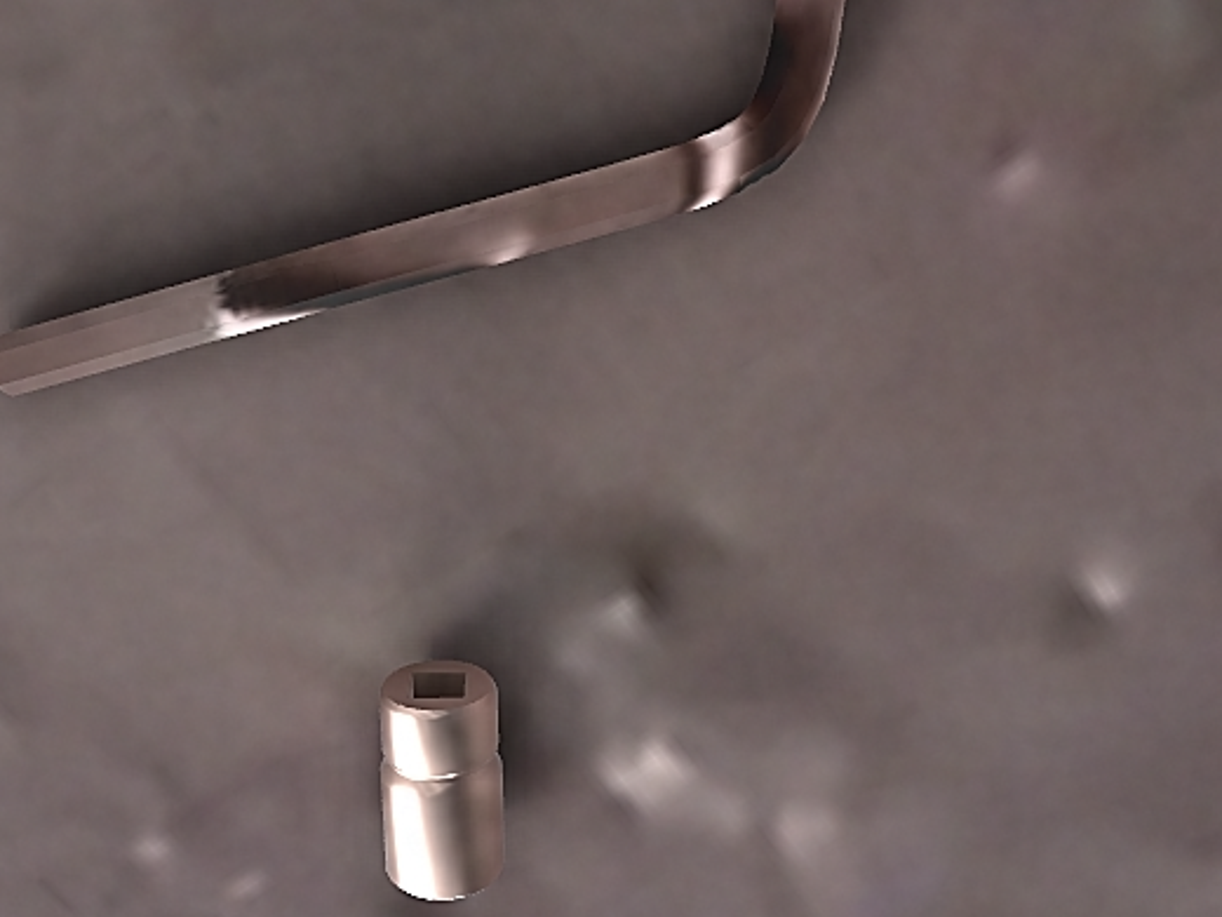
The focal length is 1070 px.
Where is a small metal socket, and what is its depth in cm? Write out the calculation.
Location: (426, 753)
Edge pixels: (437, 660), (445, 900)
Size in pixels = √((445 − 437)² + (900 − 660)²) = 240 px
Physical size ≈ 2.8 cm
Distance from the camera = focal length × physical size ÷ size in pixels = 1070 × 2.8 ÷ 240 = 12.5 cm
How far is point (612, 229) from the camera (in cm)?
11.7
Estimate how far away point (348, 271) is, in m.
0.12
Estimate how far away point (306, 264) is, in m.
0.12
